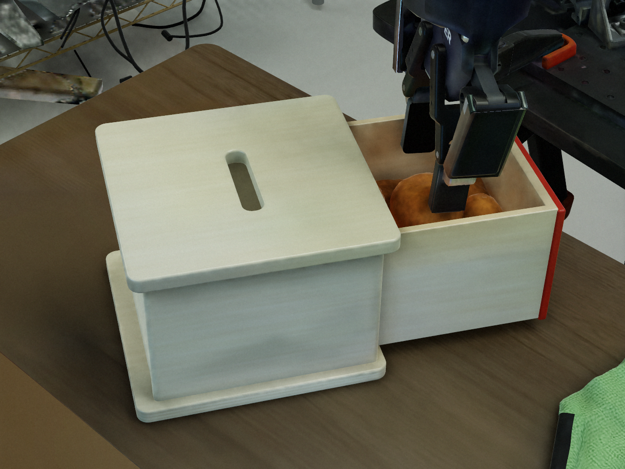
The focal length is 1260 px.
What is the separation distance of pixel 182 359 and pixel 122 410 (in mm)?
56

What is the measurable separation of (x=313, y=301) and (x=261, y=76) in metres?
0.346

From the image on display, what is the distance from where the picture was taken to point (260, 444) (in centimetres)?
71.8

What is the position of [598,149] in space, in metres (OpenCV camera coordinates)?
(0.210, -0.063, 0.924)

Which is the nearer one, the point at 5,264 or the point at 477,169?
the point at 477,169

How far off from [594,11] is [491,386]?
400 millimetres

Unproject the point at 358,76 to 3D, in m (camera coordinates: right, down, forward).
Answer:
(0.086, -0.293, 2.333)

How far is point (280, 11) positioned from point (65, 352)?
181.9cm

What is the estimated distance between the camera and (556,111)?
3.152 feet

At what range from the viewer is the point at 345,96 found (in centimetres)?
228.1

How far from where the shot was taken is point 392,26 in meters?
1.057

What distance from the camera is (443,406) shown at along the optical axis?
74.1 centimetres

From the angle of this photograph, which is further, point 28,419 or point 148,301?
point 148,301

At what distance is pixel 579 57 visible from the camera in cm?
100.3

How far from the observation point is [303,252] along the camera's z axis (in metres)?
0.677

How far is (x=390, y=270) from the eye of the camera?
0.725 metres

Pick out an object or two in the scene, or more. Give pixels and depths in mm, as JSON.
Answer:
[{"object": "white box", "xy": [208, 288], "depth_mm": 682}]

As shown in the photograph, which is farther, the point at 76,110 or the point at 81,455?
the point at 76,110
